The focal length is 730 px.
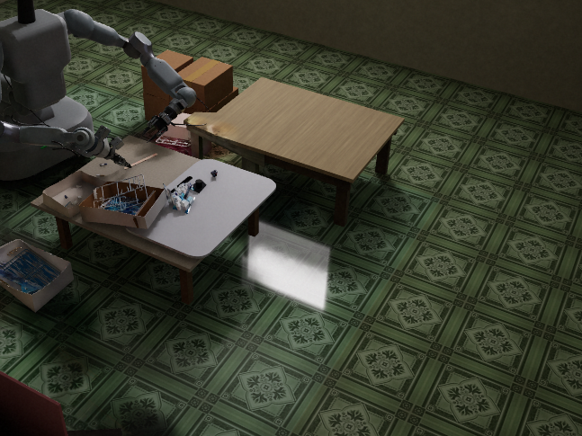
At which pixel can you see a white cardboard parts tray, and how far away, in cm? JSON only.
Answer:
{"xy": [62, 188], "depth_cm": 309.3}

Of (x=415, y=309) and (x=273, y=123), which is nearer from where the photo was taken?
(x=415, y=309)

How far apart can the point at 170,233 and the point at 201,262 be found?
0.330 metres

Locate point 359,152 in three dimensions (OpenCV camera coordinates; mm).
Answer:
(311, -299, 3344)

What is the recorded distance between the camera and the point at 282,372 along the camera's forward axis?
269.3cm

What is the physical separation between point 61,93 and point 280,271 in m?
1.290

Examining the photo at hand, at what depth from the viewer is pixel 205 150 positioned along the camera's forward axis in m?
3.812

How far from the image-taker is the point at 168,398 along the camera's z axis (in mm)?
2574

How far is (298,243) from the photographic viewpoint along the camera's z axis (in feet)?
10.786

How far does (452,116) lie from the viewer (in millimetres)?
4271

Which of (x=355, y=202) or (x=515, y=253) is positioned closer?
(x=515, y=253)

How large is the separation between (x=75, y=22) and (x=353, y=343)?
72.71 inches

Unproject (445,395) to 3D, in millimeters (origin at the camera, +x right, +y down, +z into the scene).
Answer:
(555, 639, 2645)

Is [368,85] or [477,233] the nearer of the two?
[477,233]

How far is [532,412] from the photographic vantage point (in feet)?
8.556

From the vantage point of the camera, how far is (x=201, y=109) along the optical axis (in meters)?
3.834

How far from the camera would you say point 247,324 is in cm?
287.8

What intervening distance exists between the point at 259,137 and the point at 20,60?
108.6 centimetres
